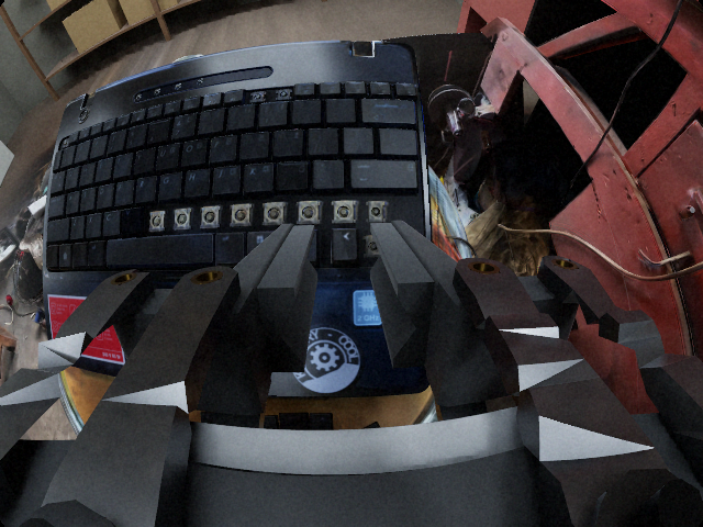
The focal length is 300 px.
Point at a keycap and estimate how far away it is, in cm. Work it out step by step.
Pixel: (341, 238)
Edges: (344, 228), (344, 264)
Size in the image = 264 - 228 = 36 px
Real size: about 1.8 cm
Depth = focal length * real size / size in the image = 300 * 1.8 / 36 = 15.0 cm
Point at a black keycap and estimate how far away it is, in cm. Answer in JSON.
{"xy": [133, 217], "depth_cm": 14.2}
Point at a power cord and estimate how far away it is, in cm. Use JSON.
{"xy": [579, 239], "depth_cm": 30.3}
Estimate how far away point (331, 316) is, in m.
0.149
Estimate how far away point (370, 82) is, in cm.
14.7
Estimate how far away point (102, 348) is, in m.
0.143
